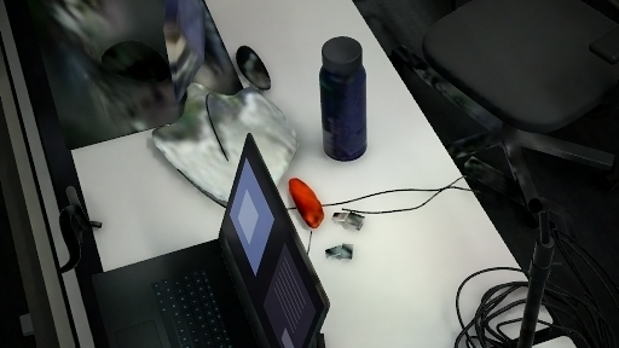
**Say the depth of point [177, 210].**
~7.1 feet

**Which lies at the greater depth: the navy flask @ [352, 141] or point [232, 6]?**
point [232, 6]

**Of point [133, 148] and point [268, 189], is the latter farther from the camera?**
no

